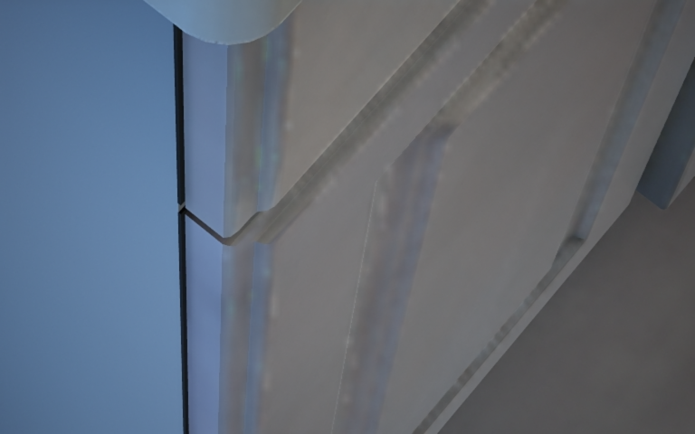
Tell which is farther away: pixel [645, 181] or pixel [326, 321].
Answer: It's pixel [645, 181].
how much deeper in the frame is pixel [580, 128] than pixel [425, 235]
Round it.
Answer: Around 13 cm, I think.
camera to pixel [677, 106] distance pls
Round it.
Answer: That's 117 cm.
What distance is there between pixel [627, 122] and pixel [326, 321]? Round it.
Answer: Roughly 34 cm.
